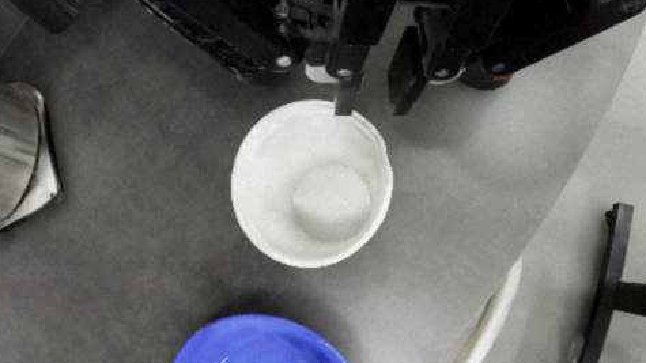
The cup @ x=294, y=178 right of the gripper?
[1] Yes
[2] No
-> 2
Which one are the fingertips closer to: the spot at x=331, y=192 or the spot at x=573, y=132?
[1] the spot at x=331, y=192
[2] the spot at x=573, y=132
-> 1
tcp to the cup @ x=294, y=178 along the approach axis, how far
[1] 17.7 cm
[2] 11.4 cm
-> 2
Along the gripper's pointing direction, how far is the fingertip plane from the spot at x=600, y=105?
[1] 9.5 cm
[2] 18.0 cm
-> 1
In the gripper frame, how far must I translate up or down so I'm aligned with the cup @ x=294, y=178?
-> 0.9 cm down
If you want to line up with the spot at x=600, y=105, is it a left or a right move?
[1] left
[2] right
-> 2
